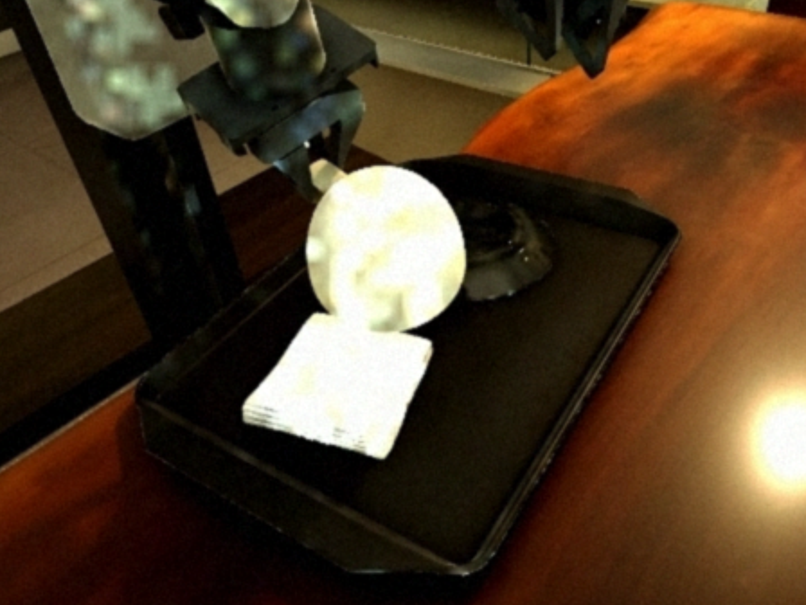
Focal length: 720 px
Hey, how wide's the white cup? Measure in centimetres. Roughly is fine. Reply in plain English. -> About 10 cm.
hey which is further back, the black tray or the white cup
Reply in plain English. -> Probably the black tray.
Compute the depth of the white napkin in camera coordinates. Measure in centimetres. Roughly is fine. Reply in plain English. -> Depth: 52 cm.
